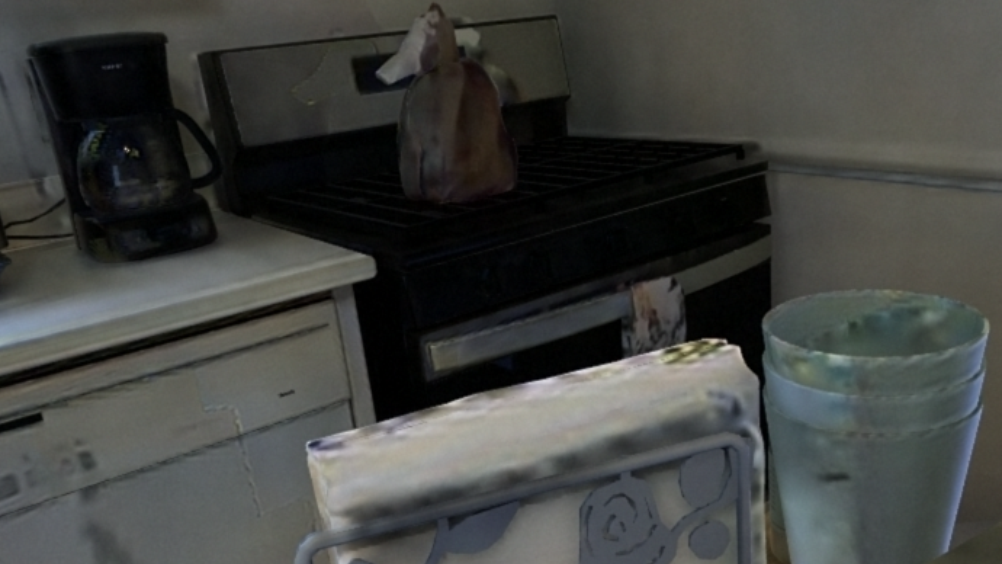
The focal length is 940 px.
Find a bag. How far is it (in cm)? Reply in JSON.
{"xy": [469, 138], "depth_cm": 140.7}
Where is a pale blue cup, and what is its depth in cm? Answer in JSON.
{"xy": [888, 353], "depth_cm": 43.7}
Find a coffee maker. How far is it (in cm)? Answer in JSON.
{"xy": [121, 85], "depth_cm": 136.1}
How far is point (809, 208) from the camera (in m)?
1.74
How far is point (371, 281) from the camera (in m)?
1.37
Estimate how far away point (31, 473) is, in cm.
110.6
